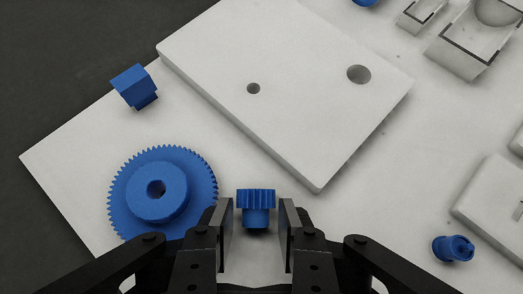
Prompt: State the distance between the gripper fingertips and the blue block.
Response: Approx. 108mm.

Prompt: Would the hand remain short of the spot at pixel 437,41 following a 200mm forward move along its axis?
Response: No.

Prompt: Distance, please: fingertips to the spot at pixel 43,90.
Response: Approx. 185mm.

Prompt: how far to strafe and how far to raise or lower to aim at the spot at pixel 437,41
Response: 131mm to the right, 104mm up.

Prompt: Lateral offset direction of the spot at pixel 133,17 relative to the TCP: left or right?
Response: Left.

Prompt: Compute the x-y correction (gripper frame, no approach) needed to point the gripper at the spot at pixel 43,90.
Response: 157mm to the left, 70mm up.

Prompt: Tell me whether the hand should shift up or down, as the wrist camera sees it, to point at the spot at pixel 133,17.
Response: Up.

